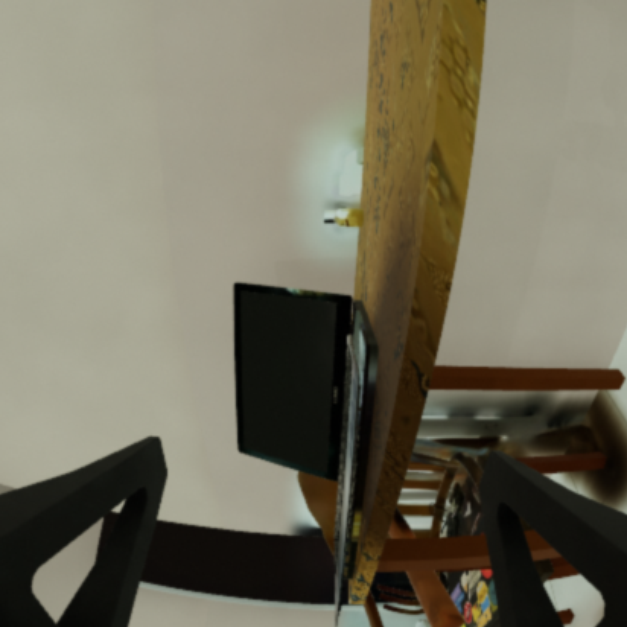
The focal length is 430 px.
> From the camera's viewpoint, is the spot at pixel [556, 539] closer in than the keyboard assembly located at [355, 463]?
Yes
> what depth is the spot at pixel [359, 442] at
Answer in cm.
About 48.6 cm.
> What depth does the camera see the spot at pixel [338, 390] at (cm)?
It's about 74.6 cm away.
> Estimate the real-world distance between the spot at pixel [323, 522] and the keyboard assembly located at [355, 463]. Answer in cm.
Approximately 89.3 cm.
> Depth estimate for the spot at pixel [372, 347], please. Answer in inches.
I'd estimate 18.2 in.
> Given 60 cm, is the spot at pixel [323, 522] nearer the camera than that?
No
